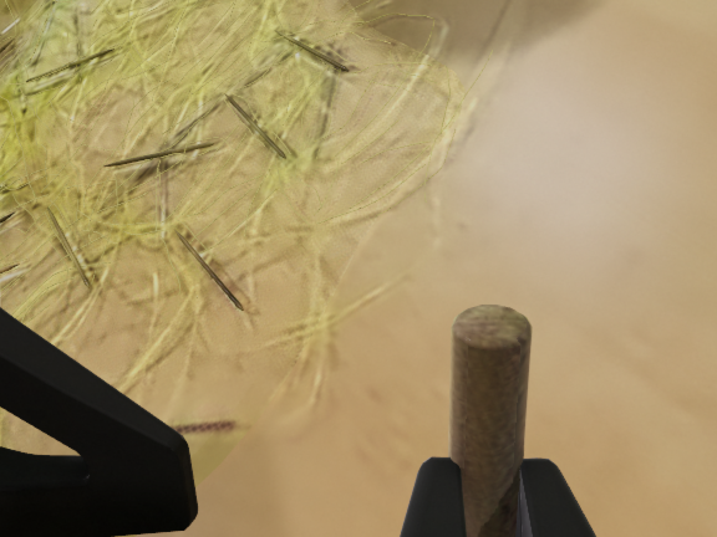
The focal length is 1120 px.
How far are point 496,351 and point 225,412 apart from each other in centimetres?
22.0

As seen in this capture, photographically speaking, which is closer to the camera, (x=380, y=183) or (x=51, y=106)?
(x=380, y=183)

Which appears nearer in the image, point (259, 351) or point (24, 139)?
point (259, 351)

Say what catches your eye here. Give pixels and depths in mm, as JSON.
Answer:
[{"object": "thin rod", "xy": [481, 352], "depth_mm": 92}]

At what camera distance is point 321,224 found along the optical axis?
1.060ft

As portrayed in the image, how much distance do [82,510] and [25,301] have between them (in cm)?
22.4

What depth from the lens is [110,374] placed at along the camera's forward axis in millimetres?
333

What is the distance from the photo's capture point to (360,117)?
0.338 meters

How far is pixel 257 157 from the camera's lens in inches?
13.85

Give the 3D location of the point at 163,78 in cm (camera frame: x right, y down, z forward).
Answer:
(-6.8, -6.7, 39.7)

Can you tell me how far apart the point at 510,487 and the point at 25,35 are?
0.403m

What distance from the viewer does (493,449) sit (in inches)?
3.81

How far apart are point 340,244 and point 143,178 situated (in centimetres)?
9.0

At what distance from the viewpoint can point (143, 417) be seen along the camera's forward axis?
0.484 ft

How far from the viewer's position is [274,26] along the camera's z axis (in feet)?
1.253

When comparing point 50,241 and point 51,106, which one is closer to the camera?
point 50,241

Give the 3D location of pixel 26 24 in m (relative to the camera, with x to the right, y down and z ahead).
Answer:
(-0.134, -0.099, 0.461)

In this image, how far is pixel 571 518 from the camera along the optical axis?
9.1 cm
